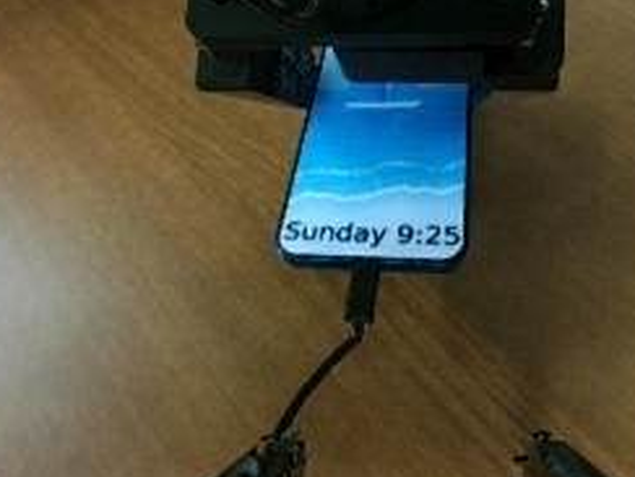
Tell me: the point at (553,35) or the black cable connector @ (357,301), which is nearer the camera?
point at (553,35)
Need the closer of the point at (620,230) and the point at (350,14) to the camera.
point at (350,14)
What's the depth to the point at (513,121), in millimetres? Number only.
290
